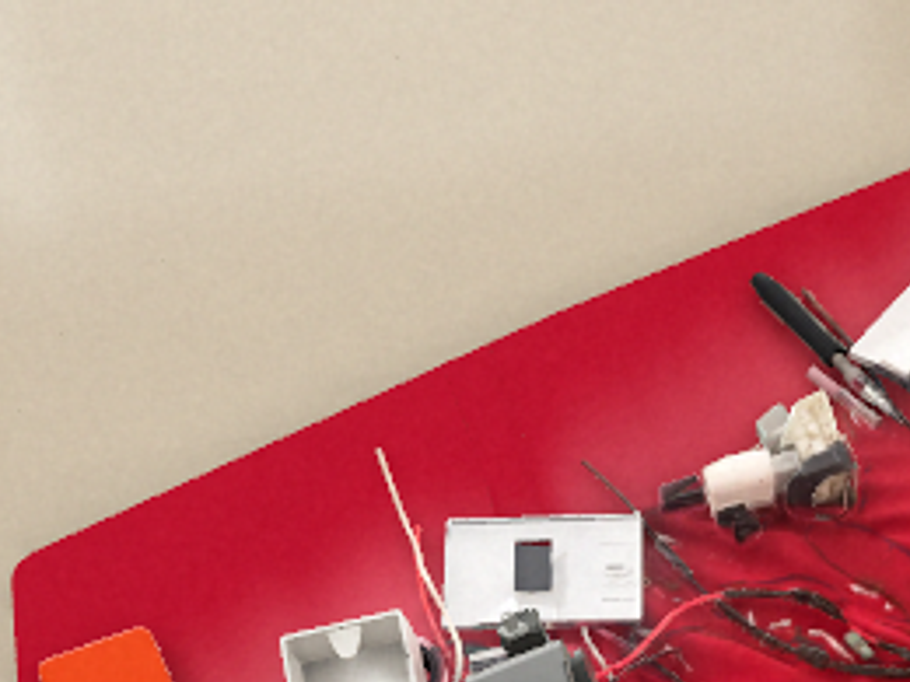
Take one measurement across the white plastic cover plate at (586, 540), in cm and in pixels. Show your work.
Physical span ≈ 12.5 cm
Opposite edges: (444, 571), (639, 571)
Apparent span = 639 − 444 = 195 px
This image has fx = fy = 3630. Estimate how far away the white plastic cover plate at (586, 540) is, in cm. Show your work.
Depth = focal length × physical span / apparent span = 3630 × 12.5 / 195 = 232.7 cm
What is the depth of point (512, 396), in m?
2.437
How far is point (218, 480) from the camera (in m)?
2.403
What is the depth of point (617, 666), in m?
2.242
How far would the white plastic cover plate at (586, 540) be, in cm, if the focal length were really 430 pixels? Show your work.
Depth = focal length × physical span / apparent span = 430 × 12.5 / 195 = 27.6 cm
